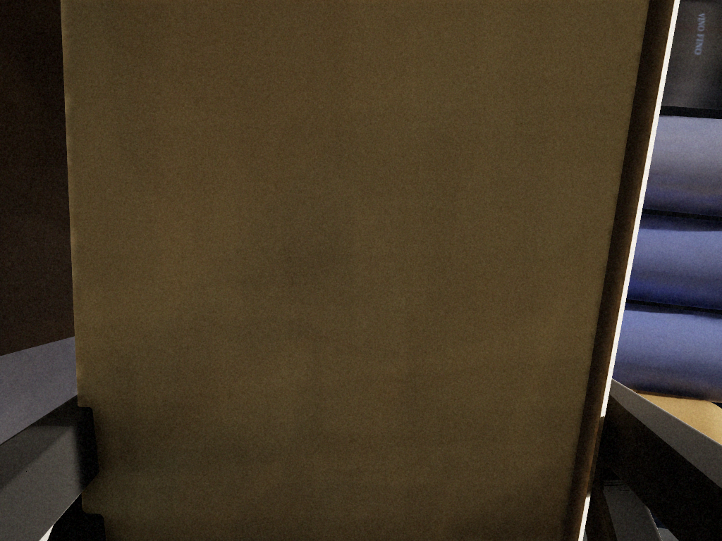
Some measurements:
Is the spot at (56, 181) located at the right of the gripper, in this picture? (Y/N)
N

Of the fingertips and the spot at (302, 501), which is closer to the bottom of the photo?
The spot at (302, 501) is nearer the bottom of the photo than the fingertips.

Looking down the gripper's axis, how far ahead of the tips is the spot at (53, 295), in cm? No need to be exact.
It's 9 cm.

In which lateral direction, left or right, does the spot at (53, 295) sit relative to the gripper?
From what I can see, left.

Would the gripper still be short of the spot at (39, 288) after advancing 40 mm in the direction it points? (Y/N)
Y

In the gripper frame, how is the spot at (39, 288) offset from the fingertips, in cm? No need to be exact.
It's 8 cm to the left, 3 cm down and 8 cm forward.

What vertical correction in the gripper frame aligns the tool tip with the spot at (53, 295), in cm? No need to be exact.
For the arm to point straight at the spot at (53, 295), its up/down shift in the end effector's frame is 4 cm down.

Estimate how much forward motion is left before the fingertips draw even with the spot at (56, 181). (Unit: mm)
I'd say 99 mm.

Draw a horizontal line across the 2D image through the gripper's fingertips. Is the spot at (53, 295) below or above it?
The spot at (53, 295) appears above the gripper's fingertips in the 2D image.

